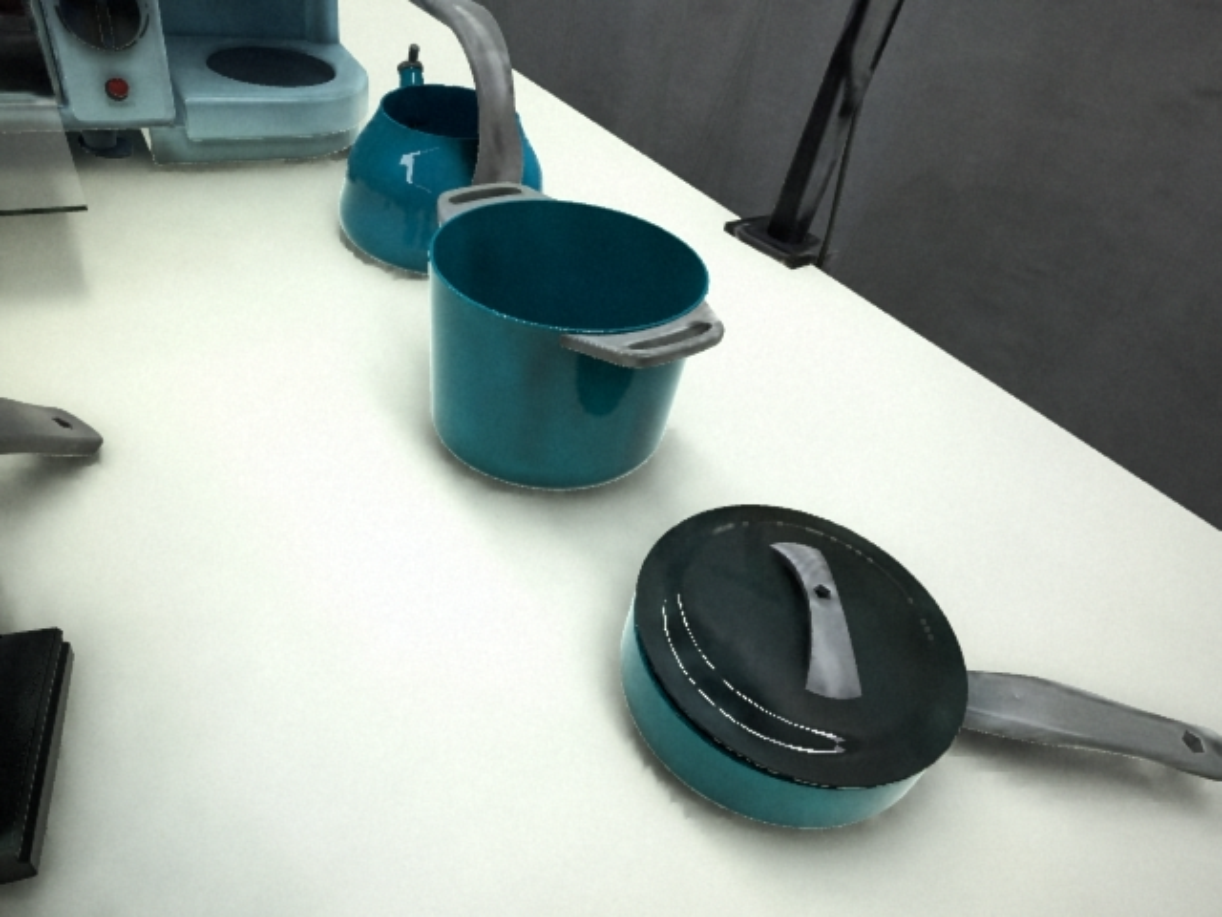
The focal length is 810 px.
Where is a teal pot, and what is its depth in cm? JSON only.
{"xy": [543, 400], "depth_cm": 30.7}
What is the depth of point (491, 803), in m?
0.24
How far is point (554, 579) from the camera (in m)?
0.31
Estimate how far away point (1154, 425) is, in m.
0.65
